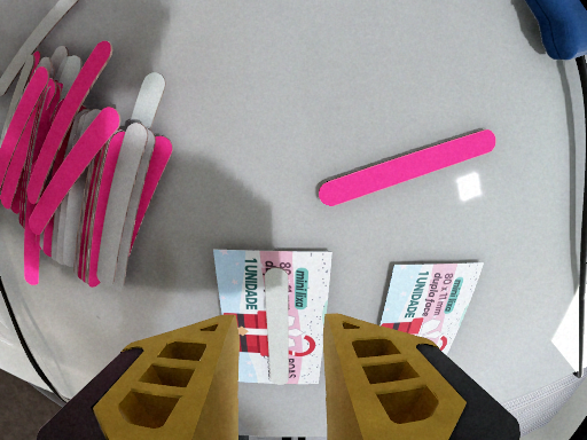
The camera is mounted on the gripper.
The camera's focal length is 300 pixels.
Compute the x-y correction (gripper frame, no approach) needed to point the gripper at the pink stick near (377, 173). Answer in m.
Move the gripper 0.038 m to the right and 0.040 m up.
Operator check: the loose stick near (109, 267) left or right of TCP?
Left, judging by the image.
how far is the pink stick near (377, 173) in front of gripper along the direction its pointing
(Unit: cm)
Something like 3.6 cm.
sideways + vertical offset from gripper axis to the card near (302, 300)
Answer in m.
The alignment correction needed for the card near (302, 300) in the gripper frame is 0.009 m to the right and 0.019 m down.
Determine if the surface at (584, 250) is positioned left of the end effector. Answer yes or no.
no
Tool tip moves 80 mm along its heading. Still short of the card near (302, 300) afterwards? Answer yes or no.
no
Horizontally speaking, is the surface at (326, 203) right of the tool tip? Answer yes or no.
yes
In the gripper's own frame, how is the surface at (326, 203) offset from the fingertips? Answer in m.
The hand-frame displacement from the fingertips to the surface at (326, 203) is 0.018 m to the right, 0.027 m up and 0.036 m forward.
